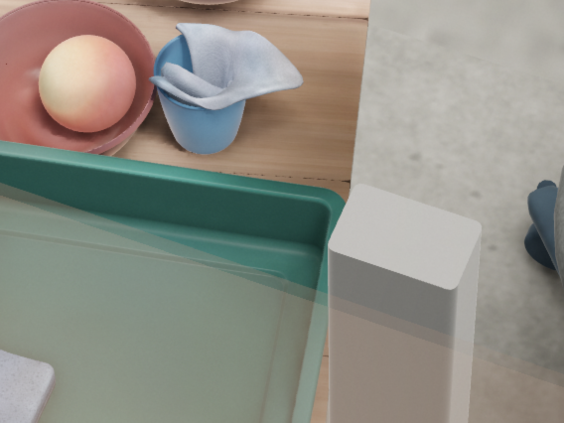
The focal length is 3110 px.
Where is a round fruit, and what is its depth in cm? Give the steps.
Pixel: (73, 79)
Edges: (53, 49), (121, 118)
Size in pixels = √((121 - 53)² + (118 - 49)²) = 97 px
Real size ≈ 7.3 cm
Depth = focal length · real size / size in pixels = 3110 · 7.3 / 97 = 234.1 cm
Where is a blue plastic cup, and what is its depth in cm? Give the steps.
Pixel: (200, 122)
Edges: (166, 118), (238, 129)
Size in pixels = √((238 - 166)² + (129 - 118)²) = 73 px
Real size ≈ 5.6 cm
Depth = focal length · real size / size in pixels = 3110 · 5.6 / 73 = 238.6 cm
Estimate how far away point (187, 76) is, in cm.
230.7
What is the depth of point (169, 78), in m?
2.309
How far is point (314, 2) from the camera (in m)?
2.437
